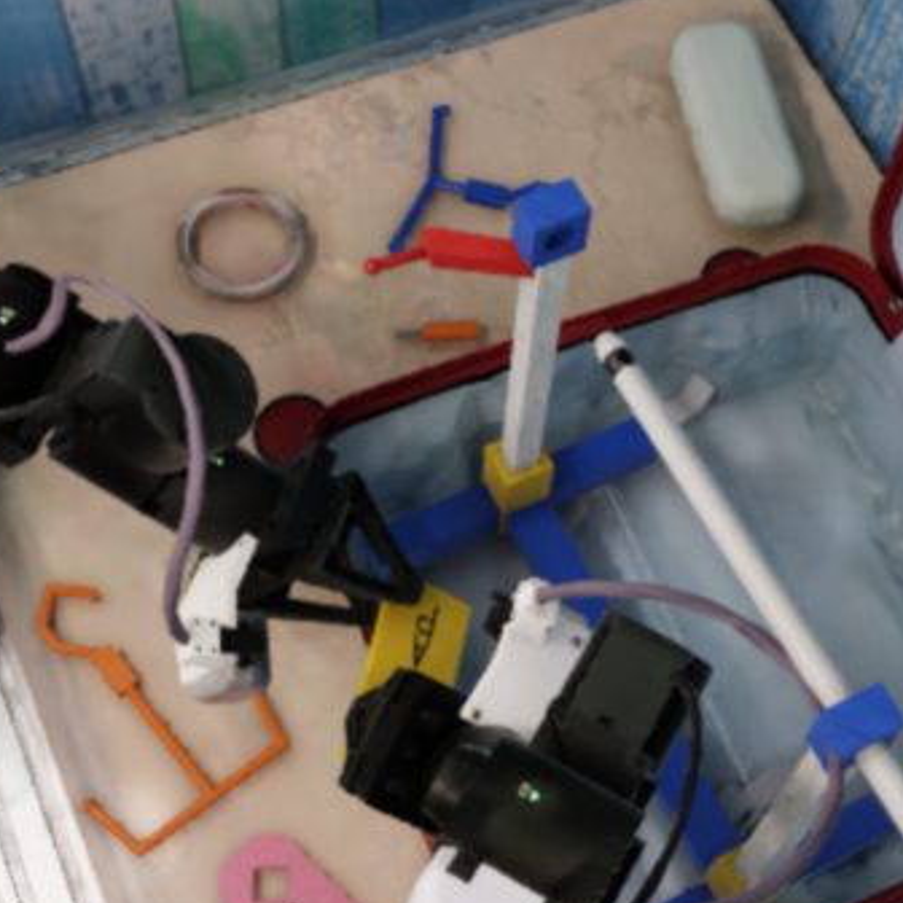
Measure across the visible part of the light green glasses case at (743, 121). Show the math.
Actual span ≈ 7.2 cm
Edges: (691, 139), (779, 110)
Span in the image = √((779 - 691)² + (139 - 110)²) = 93 px
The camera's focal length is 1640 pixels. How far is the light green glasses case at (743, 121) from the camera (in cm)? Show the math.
Distance = focal length · actual span / span in the image = 1640 · 7.2 / 93 = 127.0 cm
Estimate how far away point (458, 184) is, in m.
1.249
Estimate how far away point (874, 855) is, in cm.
101.5
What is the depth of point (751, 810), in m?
1.061
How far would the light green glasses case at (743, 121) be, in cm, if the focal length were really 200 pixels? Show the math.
Distance = focal length · actual span / span in the image = 200 · 7.2 / 93 = 15.5 cm
